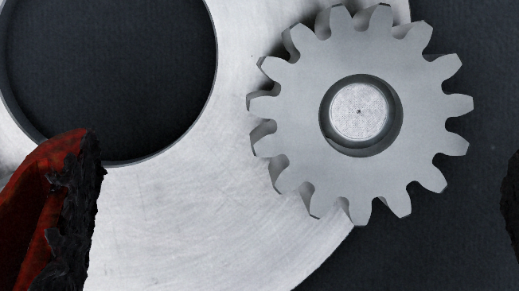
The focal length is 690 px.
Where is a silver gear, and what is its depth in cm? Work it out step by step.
Location: (294, 151)
Edge pixels: (267, 168), (459, 56)
Apparent size = √((459 - 267)² + (168 - 56)²) = 222 px
Real size ≈ 4.5 cm
Depth = focal length · real size / apparent size = 690 · 4.5 / 222 = 14.0 cm
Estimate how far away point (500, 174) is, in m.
0.162
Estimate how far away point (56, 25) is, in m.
0.163
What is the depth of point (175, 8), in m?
0.161
